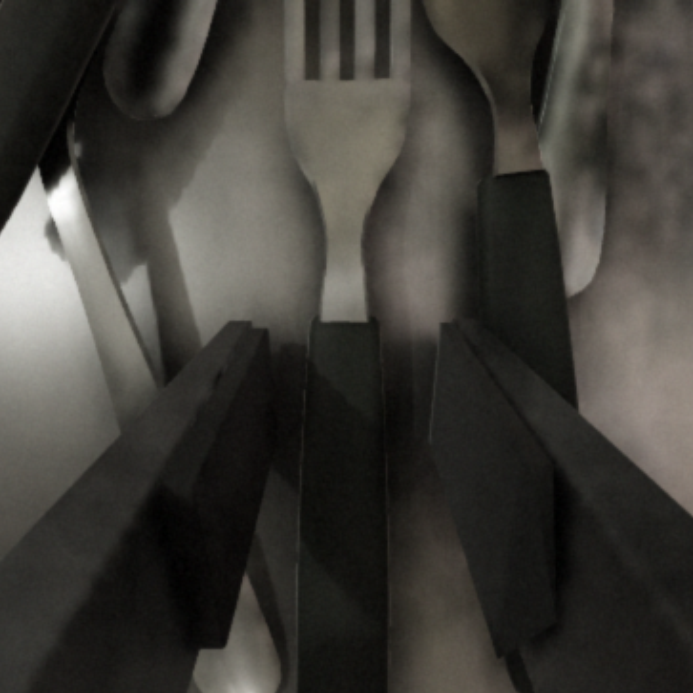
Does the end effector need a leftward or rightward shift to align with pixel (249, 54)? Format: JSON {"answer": "left"}
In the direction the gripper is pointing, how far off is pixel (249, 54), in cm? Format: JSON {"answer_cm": 3.2}
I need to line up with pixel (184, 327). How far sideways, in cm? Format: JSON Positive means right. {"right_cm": -3.3}
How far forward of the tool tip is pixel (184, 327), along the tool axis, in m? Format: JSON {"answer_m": 0.010}
